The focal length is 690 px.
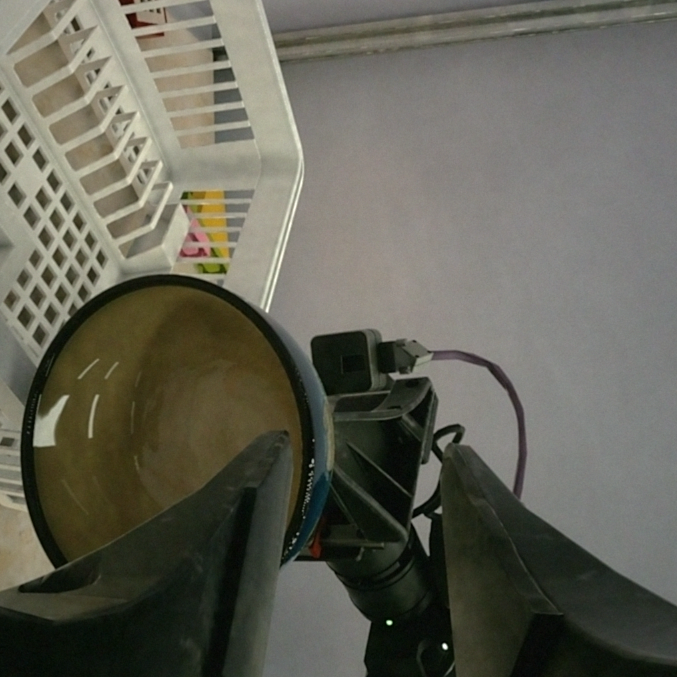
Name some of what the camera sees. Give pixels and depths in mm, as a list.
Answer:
- white dish rack (131, 79): 625 mm

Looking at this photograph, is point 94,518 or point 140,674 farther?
point 94,518

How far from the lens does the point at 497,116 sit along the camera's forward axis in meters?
0.828

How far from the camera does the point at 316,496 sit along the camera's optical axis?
0.227m

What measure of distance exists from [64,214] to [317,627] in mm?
626

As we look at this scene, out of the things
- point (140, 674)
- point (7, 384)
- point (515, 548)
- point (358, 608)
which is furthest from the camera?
point (358, 608)

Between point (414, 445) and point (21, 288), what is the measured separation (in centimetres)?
30.4

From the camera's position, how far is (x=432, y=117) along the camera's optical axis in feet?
2.782

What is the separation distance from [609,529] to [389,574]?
494 mm

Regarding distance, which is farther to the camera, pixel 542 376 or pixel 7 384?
pixel 542 376

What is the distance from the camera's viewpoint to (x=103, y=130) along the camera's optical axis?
50.6cm

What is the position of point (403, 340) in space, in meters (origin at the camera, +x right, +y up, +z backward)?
(0.041, -0.001, -0.440)

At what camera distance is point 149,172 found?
66.3 cm

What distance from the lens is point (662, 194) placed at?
784 millimetres

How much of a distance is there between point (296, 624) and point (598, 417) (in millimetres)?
469

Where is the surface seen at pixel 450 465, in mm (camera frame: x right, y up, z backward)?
(22, -25, -134)

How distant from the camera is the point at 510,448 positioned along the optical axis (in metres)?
0.830

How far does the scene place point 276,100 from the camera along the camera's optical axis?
0.633 m
